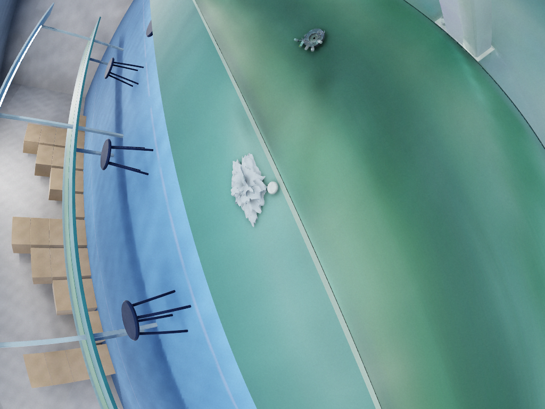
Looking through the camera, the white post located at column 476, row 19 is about 175mm away.
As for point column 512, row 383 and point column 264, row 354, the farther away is point column 264, row 354.
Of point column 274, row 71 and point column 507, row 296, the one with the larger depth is point column 274, row 71.
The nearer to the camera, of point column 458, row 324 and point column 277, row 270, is point column 458, row 324.
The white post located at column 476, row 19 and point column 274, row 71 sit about 369mm from each other.
